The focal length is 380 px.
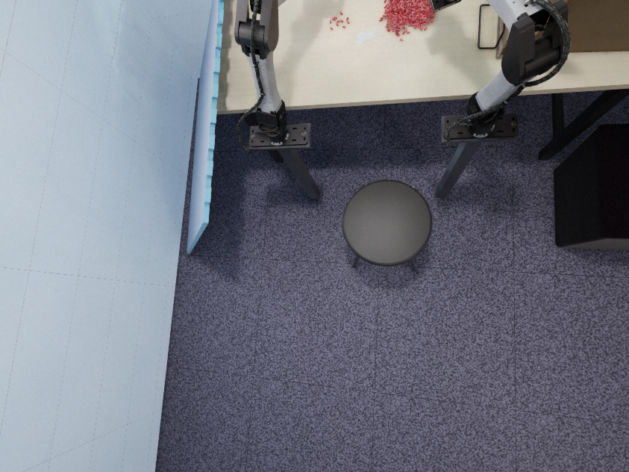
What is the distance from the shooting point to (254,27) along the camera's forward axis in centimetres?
85.7

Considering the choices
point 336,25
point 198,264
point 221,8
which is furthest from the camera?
point 198,264

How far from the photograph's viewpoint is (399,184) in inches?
57.84

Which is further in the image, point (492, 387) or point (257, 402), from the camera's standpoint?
point (257, 402)

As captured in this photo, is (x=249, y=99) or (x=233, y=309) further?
(x=233, y=309)

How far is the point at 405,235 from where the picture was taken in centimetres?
143.5

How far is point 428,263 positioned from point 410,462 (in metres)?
0.90

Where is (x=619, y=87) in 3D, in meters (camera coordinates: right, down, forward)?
(0.868, -0.425, 1.126)

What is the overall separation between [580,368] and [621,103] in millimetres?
1213

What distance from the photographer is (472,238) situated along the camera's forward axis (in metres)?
1.82

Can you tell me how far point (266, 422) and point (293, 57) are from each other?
1636 mm

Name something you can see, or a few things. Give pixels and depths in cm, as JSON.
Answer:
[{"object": "round stool", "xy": [387, 206], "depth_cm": 146.3}, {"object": "blue foam mat", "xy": [210, 139], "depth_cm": 113.5}]

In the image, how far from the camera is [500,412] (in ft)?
5.54

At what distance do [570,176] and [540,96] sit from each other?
49.0 centimetres

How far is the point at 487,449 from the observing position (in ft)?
5.49

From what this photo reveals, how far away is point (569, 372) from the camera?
65.83 inches

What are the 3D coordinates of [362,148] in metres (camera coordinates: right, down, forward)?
(0.249, -0.457, 1.984)

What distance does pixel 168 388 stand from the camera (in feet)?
6.41
